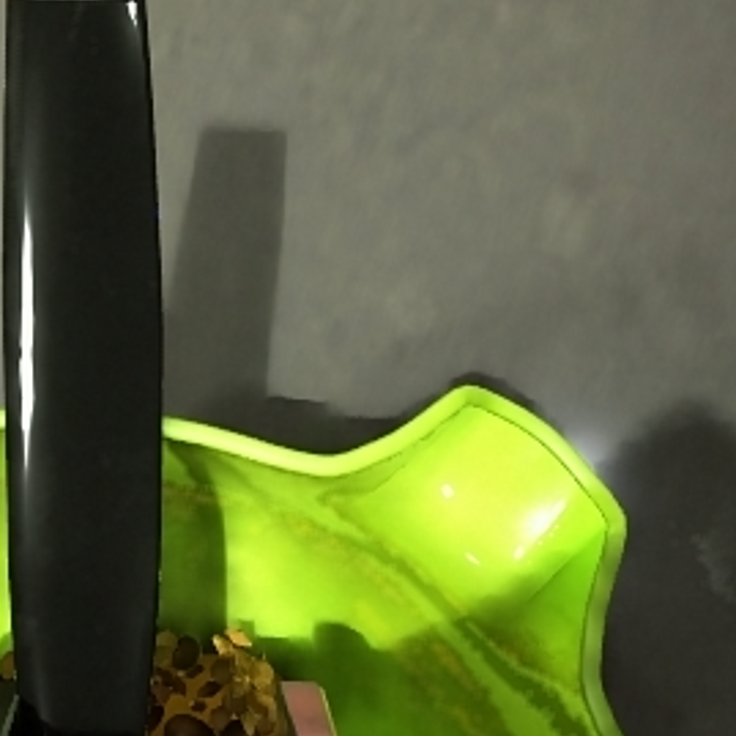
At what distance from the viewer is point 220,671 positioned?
0.802 feet

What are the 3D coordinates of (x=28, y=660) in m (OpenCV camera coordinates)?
(-0.049, 0.042, 0.176)

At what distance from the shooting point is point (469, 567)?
199 millimetres

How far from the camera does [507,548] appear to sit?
0.648 feet

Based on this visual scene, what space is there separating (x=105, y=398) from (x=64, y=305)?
1.4 cm

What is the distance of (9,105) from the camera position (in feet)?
0.491

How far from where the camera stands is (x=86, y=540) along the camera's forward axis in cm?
17.2

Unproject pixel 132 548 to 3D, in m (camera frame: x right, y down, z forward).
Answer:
(-0.033, 0.025, 0.173)

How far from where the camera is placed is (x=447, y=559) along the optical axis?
20.0 cm

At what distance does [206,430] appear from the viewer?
0.174 metres

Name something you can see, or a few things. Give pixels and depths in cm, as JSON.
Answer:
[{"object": "black spoon", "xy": [91, 616], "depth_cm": 17.5}]

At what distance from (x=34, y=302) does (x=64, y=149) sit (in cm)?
2.1

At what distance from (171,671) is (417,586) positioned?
0.213ft

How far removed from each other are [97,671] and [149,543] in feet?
0.070

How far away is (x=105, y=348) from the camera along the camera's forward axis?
0.536ft
